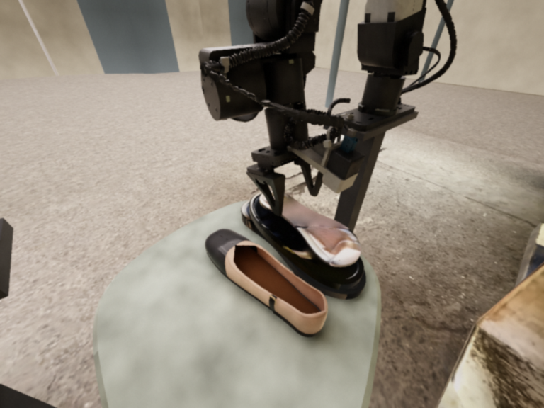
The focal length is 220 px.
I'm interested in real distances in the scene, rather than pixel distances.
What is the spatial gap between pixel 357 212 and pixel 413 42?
0.35 metres

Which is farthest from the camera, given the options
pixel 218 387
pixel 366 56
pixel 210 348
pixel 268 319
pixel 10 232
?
pixel 366 56

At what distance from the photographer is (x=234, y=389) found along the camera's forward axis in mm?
225

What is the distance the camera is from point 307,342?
26.0 centimetres

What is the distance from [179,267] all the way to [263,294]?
0.15m

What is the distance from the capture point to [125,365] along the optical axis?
0.24 m

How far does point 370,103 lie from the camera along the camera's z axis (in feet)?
1.30

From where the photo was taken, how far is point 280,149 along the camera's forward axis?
307mm

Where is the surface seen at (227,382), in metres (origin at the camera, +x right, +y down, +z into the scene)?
(-0.046, 0.183, 0.229)

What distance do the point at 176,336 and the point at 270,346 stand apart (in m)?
0.11

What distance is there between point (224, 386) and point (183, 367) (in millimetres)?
49

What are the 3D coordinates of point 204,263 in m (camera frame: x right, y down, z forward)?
(-0.105, 0.093, 0.347)

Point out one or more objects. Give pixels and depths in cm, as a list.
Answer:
- black sandal [268, 224]: 37.7 cm

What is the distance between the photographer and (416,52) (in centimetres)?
33.0

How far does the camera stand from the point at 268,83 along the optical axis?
27.4 cm

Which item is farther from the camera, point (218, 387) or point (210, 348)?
point (210, 348)

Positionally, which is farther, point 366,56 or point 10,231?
point 366,56

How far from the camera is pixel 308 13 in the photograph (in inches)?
8.12
